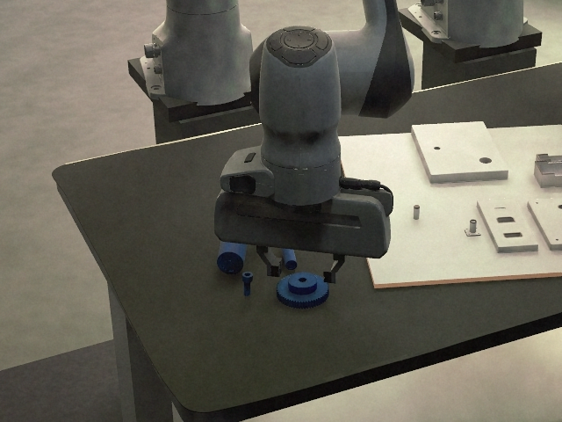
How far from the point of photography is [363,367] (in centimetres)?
128.6

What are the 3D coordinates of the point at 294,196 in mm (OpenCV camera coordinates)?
(15, -16, 1291)

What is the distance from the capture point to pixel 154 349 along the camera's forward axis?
1321mm

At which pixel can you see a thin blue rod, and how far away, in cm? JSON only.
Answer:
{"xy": [291, 254], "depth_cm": 145.4}

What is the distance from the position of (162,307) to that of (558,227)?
504 millimetres

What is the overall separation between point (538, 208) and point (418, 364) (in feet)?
1.083

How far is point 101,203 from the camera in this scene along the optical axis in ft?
5.253

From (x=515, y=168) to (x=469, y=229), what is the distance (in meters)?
0.184

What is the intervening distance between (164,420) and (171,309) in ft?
0.797

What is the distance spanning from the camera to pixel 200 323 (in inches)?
53.62

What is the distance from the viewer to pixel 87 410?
2.535m

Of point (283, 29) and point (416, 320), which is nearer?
point (283, 29)

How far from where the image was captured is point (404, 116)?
180.9 cm

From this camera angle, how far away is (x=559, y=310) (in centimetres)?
136.8

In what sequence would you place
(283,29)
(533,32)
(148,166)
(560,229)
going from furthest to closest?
(533,32) → (148,166) → (560,229) → (283,29)

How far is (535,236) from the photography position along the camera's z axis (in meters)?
1.494

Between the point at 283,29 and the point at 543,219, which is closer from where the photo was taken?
the point at 283,29

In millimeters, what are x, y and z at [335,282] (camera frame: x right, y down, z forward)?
(63, 83, 1379)

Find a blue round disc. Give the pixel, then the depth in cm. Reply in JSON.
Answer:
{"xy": [305, 291], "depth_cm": 138.5}
